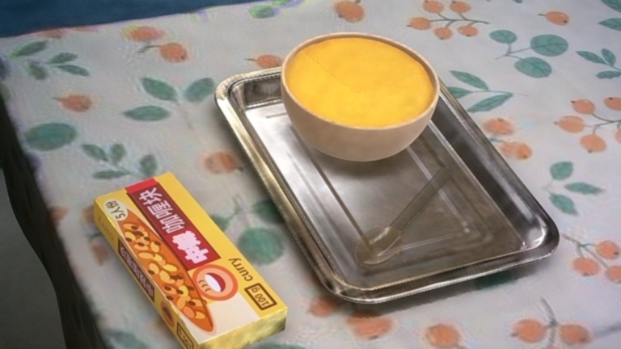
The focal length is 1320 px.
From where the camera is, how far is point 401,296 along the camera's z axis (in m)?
0.860

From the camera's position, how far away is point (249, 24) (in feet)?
3.579

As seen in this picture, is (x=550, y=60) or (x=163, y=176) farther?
(x=550, y=60)

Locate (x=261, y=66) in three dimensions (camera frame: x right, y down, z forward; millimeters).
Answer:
(-39, -87, 1062)

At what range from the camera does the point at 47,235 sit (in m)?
0.938

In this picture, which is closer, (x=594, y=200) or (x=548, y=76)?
(x=594, y=200)

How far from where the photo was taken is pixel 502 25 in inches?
44.85

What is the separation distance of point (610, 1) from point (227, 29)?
35.3 centimetres

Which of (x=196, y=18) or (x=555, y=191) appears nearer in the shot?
(x=555, y=191)

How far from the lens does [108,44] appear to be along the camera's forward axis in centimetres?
105.7

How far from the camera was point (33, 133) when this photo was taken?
97.1 centimetres

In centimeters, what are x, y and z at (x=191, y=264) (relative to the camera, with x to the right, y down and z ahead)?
(-7.7, 5.8, 85.6)

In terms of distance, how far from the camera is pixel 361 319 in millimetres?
864

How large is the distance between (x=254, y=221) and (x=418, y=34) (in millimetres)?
278

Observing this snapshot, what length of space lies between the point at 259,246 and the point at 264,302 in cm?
7.6

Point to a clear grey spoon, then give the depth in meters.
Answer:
(382, 240), 0.916 meters

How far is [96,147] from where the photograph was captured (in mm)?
966

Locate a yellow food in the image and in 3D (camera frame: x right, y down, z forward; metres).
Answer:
(373, 69), at (0.048, -0.079, 0.991)

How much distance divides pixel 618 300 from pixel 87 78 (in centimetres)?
43.4
